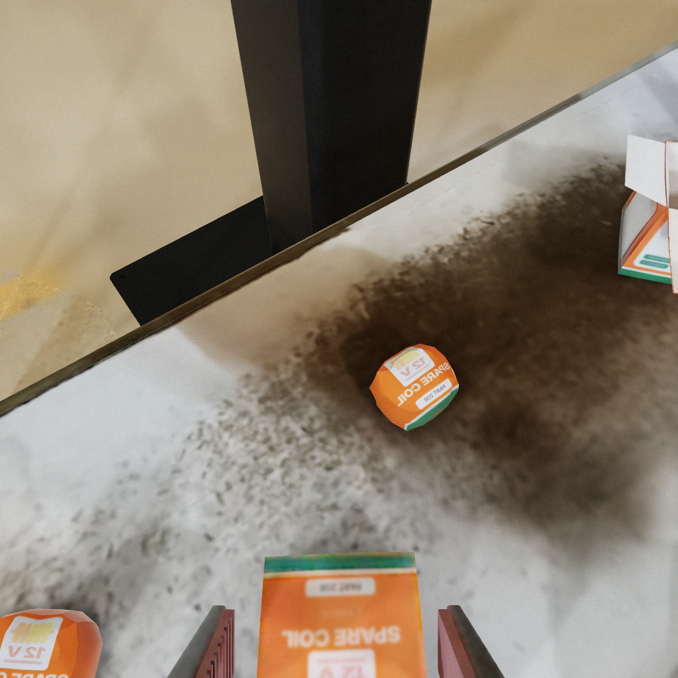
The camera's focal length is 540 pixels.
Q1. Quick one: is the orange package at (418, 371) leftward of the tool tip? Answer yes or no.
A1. No.

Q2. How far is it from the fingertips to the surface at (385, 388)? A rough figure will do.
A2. Around 0.09 m to the surface at (385, 388).

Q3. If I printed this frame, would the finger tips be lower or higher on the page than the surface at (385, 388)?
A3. In the frame, the finger tips appear lower than the surface at (385, 388).

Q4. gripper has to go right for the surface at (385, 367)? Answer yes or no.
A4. Yes.

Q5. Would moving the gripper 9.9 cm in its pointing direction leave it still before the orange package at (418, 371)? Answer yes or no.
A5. No.

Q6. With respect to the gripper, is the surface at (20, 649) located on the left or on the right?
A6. Left, I think.

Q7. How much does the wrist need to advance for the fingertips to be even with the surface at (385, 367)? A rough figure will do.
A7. That'd be 0.06 m.

